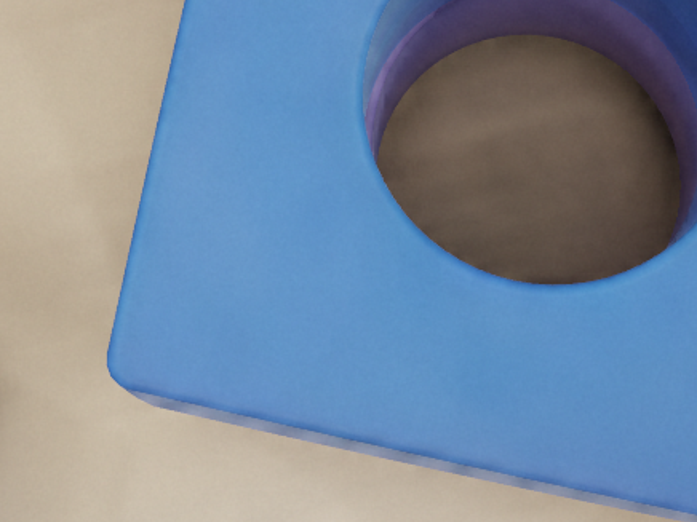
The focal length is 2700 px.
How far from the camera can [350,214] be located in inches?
10.56

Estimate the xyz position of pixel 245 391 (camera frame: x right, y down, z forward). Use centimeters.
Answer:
(-1.0, 1.3, 26.6)

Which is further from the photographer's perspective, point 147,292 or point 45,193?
point 45,193

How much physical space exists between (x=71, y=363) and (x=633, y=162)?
0.076m

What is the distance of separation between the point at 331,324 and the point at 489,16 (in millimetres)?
75

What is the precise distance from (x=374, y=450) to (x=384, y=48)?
0.046 metres

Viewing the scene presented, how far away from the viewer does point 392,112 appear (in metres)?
0.345

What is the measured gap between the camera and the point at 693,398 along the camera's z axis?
26.7 centimetres

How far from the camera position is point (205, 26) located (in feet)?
0.886

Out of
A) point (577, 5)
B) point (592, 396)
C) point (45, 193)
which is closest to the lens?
point (592, 396)

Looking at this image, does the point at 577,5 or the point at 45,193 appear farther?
the point at 45,193

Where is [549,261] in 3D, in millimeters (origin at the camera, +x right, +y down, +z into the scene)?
(26, 0, 344)

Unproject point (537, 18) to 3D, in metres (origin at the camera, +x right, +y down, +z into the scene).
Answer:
(0.023, -0.030, 0.334)

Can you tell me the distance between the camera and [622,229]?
344 mm

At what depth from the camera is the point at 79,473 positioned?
34.2 centimetres

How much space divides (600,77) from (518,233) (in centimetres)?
2.3

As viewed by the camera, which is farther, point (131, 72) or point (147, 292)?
point (131, 72)

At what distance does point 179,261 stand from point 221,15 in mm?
25

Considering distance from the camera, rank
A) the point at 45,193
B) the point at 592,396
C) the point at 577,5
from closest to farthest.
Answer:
the point at 592,396, the point at 577,5, the point at 45,193

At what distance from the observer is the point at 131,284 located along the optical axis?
26.7cm

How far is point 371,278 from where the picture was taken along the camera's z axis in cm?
26.8

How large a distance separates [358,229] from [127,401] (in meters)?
0.083

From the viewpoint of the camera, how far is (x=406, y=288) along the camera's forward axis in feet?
0.878
